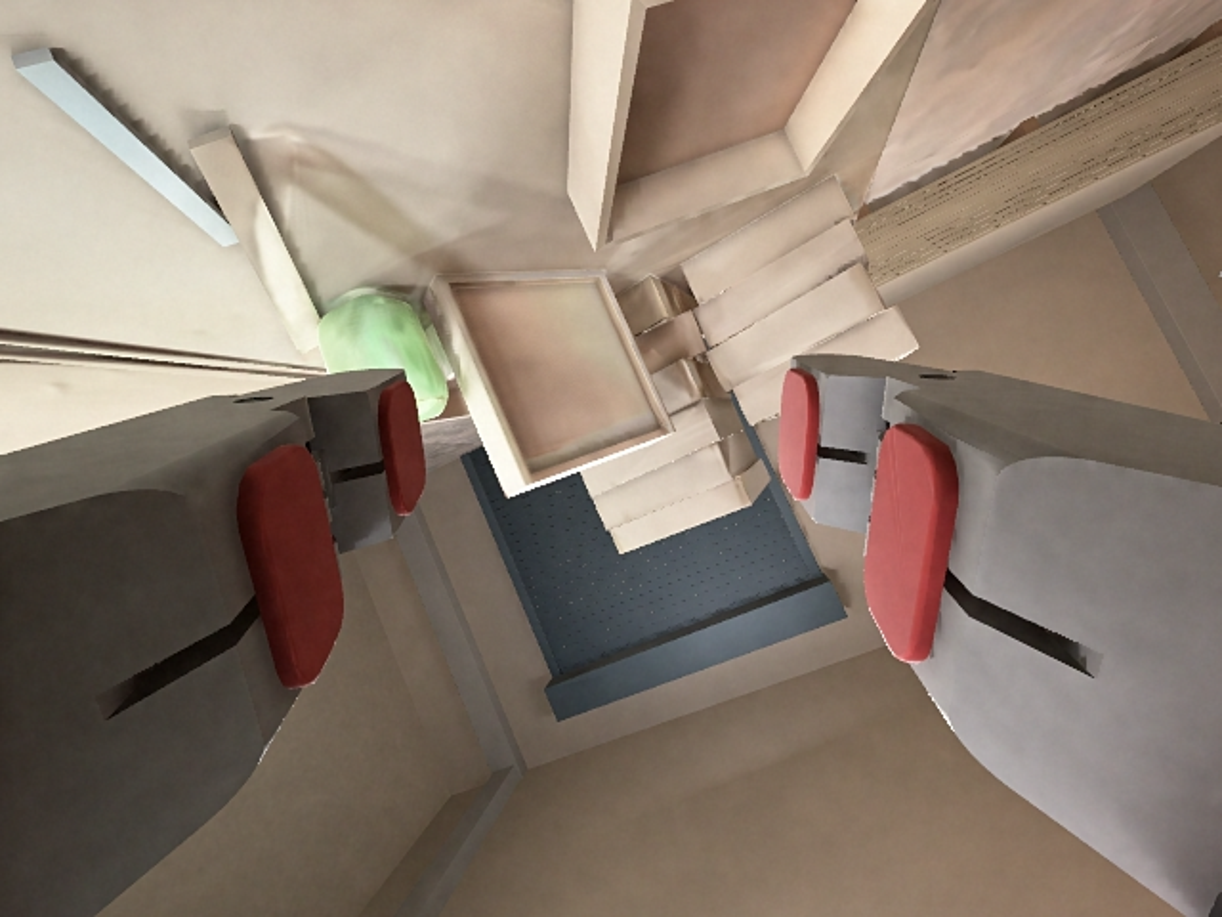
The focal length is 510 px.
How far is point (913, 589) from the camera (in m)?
0.064
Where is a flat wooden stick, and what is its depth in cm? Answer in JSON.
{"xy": [220, 169], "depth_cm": 25.6}
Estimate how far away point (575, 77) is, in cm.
29.8
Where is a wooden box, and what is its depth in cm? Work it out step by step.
Location: (569, 411)
Edge pixels: (510, 273), (591, 465)
Apparent span = sqrt((591 - 510)^2 + (465 - 273)^2) = 208 px
Physical span ≈ 20.4 cm
Distance from the camera = focal length * physical span / apparent span = 510 * 20.4 / 208 = 50.0 cm
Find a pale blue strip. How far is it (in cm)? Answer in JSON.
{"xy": [63, 94], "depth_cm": 20.2}
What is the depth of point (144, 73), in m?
0.212
